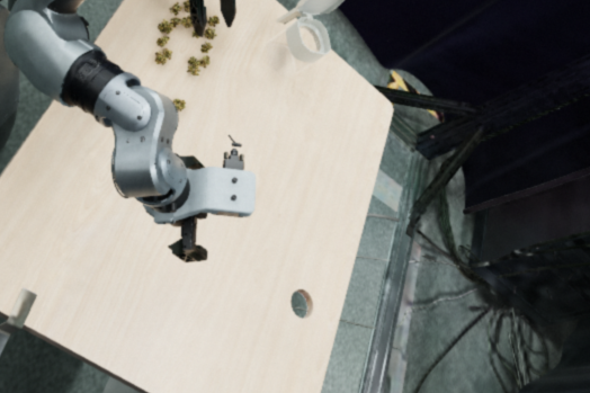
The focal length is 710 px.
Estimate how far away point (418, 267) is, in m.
2.416
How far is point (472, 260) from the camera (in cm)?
252.6
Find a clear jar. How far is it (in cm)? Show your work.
Position in the image: (311, 35)
Edges: (268, 65), (344, 0)
Span in the image = √((344 − 268)² + (65 − 0)²) = 100 px
Real span ≈ 18.7 cm
Depth = focal length × real span ÷ span in the image = 710 × 18.7 ÷ 100 = 132.8 cm
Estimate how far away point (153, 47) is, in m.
1.186
